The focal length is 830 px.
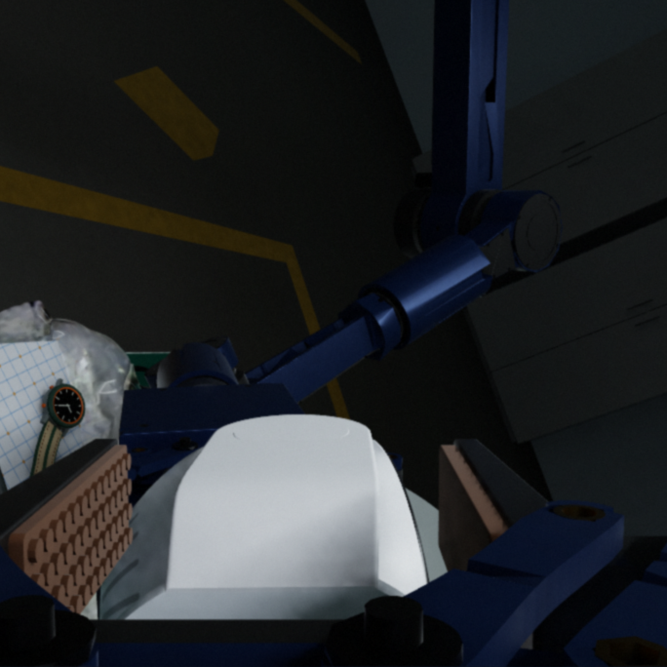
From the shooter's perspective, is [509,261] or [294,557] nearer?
[294,557]

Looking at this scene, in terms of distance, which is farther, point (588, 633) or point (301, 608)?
point (301, 608)

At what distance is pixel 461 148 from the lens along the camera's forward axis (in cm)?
78.0

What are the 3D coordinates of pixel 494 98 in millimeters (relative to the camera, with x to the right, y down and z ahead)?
(157, -228, 809)

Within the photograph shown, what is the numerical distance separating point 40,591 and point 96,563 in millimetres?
67

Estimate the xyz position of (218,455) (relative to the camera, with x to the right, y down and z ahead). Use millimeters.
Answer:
(-28, 30, 202)

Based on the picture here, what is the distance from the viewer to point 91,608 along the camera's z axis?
644 millimetres

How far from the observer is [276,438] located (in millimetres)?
221

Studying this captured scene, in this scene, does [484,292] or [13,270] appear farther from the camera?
[13,270]

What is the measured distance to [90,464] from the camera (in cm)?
14.3

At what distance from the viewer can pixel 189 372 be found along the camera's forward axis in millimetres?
448

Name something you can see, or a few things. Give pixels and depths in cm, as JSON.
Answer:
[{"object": "wristwatch", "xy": [63, 397], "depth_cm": 68.9}]

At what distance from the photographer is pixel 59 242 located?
2023 millimetres

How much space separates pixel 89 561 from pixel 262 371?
1.608 feet

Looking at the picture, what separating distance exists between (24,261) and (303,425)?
1803 mm

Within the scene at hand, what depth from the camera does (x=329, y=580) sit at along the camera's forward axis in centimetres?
16.1

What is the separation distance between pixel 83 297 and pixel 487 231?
148.2cm

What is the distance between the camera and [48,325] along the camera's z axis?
74.3 centimetres
